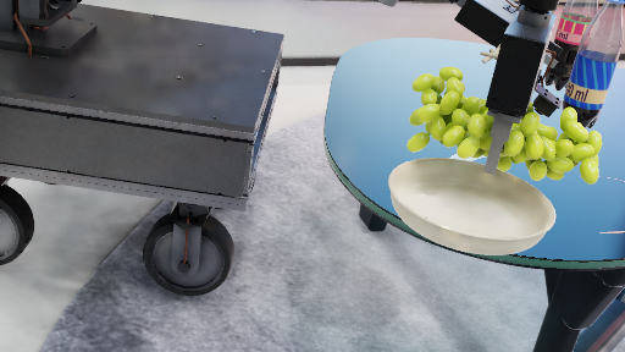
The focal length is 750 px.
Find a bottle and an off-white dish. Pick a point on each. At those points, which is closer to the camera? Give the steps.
Bottle: at (582, 83), depth ≈ 120.2 cm
Off-white dish: at (457, 218), depth ≈ 89.3 cm
Comparison: 89.3 < 120.2
Closer: off-white dish
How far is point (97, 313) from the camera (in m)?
1.24
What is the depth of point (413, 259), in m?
1.53
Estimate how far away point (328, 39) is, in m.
2.58
